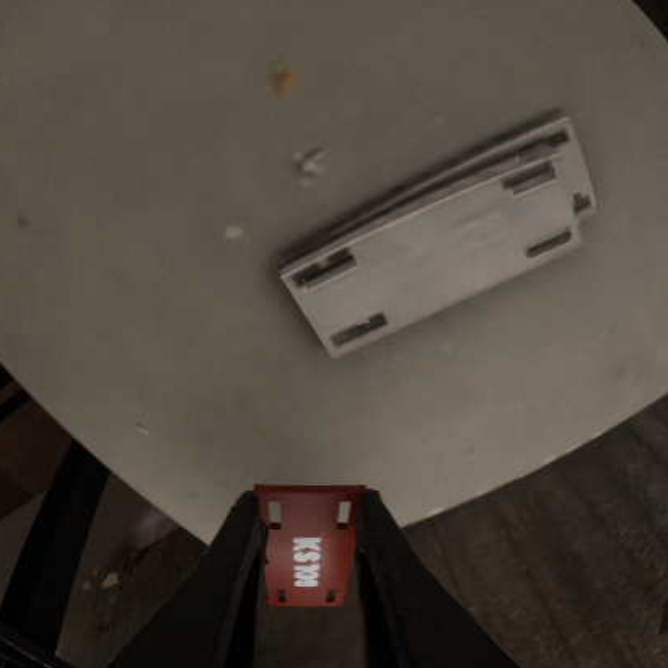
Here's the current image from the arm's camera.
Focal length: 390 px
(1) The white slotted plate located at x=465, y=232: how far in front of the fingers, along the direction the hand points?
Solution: Approx. 2.3 cm.
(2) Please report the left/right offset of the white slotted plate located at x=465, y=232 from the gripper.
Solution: 3.6 cm right or so.
